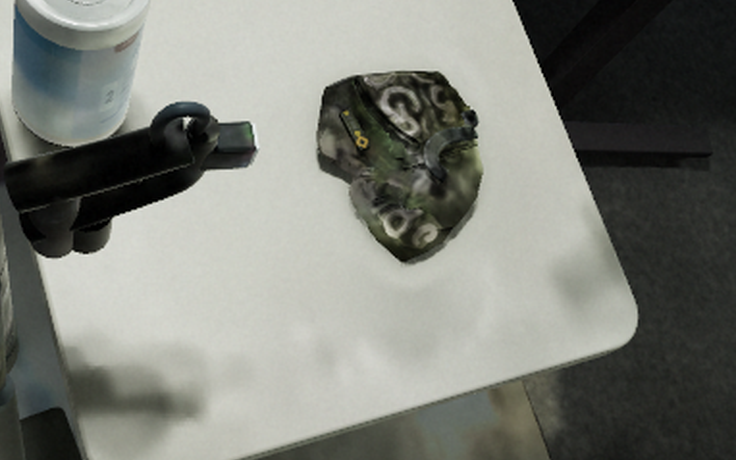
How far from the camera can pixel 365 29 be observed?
1.117 m

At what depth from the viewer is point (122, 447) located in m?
0.867

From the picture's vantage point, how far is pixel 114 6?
2.621 feet

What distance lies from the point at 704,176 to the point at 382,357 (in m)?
1.606

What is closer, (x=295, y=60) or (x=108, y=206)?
(x=108, y=206)

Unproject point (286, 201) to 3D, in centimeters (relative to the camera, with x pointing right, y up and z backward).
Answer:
(-8.3, 2.9, -100.7)

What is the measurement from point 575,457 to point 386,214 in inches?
44.84

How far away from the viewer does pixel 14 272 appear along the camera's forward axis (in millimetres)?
1761

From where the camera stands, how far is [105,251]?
3.043ft

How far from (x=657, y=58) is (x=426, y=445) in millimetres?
1169

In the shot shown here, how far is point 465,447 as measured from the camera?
1914mm

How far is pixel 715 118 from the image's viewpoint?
243.8 centimetres

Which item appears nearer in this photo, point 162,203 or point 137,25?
point 137,25

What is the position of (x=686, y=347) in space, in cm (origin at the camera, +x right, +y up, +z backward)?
(69.7, -25.7, -215.9)

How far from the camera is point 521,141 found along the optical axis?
44.53 inches

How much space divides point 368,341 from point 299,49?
330 millimetres

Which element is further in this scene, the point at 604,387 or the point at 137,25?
the point at 604,387
